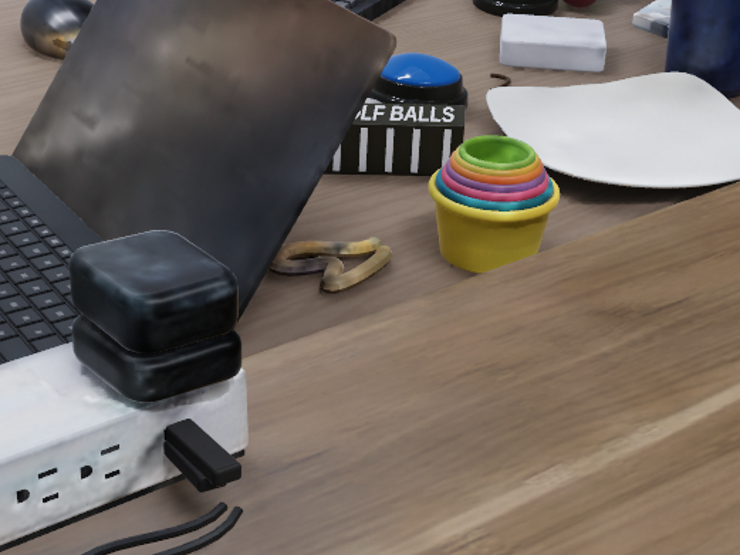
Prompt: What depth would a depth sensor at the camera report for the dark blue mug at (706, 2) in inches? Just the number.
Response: 49.0

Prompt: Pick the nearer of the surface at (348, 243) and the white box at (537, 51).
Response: surface at (348, 243)

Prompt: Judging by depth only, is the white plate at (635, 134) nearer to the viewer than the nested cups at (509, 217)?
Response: no

